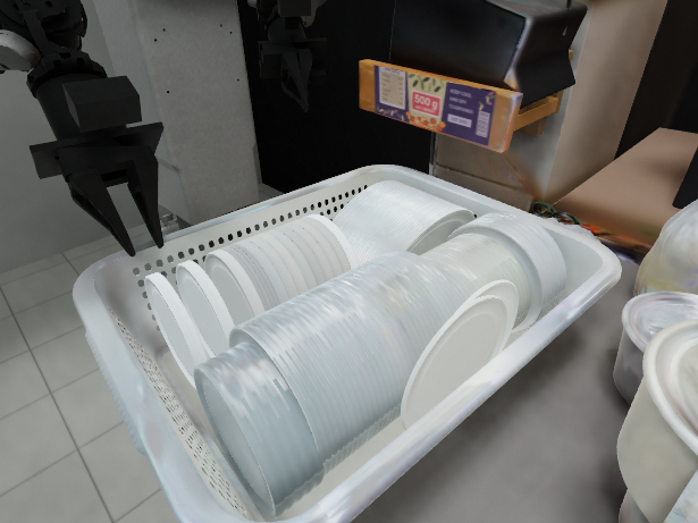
Estimate the distance from the camera to the spot at x=539, y=191.
A. 679 mm
B. 250 mm
C. 1120 mm
D. 412 mm
Answer: A.
Give me the range from the camera to the clear lids @ x=241, y=420.
A. 917 mm
B. 602 mm
C. 260 mm
D. 396 mm
Answer: C.
Which is the closer of the two, the spot at x=173, y=65 or the spot at x=494, y=495?
A. the spot at x=494, y=495
B. the spot at x=173, y=65
Answer: A.
